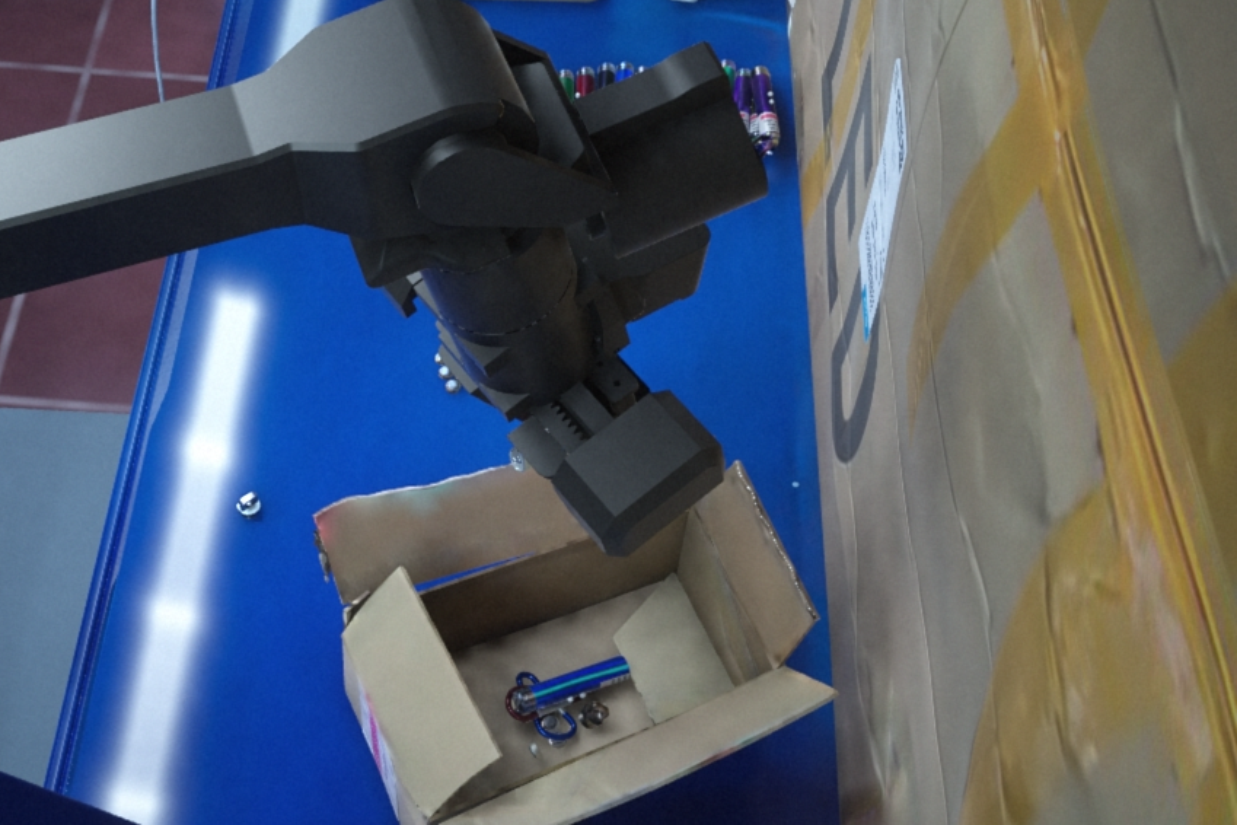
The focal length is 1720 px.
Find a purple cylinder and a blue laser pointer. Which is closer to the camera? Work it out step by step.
Purple cylinder: pixel (762, 98), depth ≈ 113.7 cm
Blue laser pointer: pixel (608, 671), depth ≈ 88.2 cm
Compare the depths: 88.2 < 113.7
Closer to the camera: blue laser pointer
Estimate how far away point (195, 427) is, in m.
0.991
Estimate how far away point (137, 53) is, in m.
2.502
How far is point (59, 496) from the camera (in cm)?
143.0
